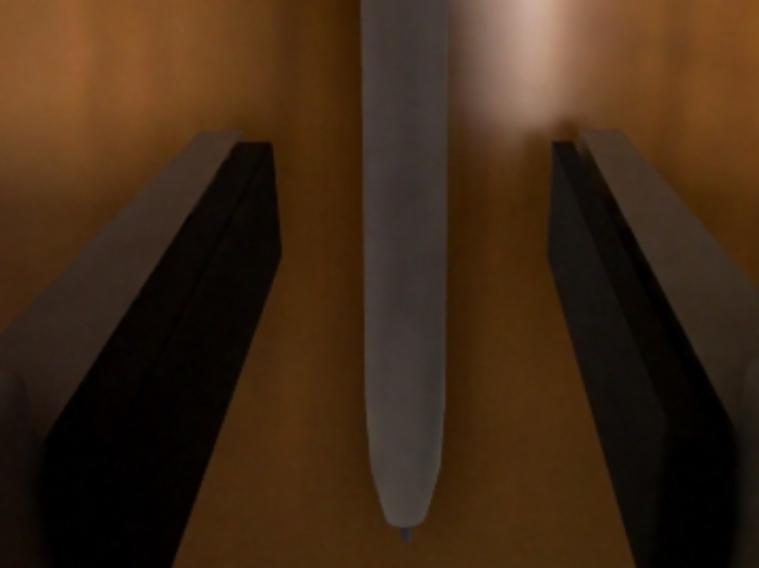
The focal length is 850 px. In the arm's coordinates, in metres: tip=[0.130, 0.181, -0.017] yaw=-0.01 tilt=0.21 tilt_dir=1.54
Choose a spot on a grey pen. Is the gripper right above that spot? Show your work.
Grey pen: pixel (410, 121)
Going straight down, the gripper lands at: (413, 189)
Offset right in the picture ≈ 0.000 m
Offset up in the picture ≈ 0.007 m
Picture right, in the arm's axes = (cos(yaw), sin(yaw)) = (cos(-0.01), sin(-0.01)) = (1.000, -0.010)
Picture up, in the arm's axes = (-sin(yaw), cos(yaw)) = (0.010, 1.000)
Move = offset right × picture right + offset up × picture up = 0.000 × (1.000, -0.010) + 0.007 × (0.010, 1.000) = (0.000, 0.007) m
Goal = tip + move = (0.130, 0.181) + (0.000, 0.007) = (0.130, 0.188) m
Length of the move = √(0.000² + 0.007²) = 0.007 m
Lined up (within 0.02 m)? 0.007 < 0.02, so yes
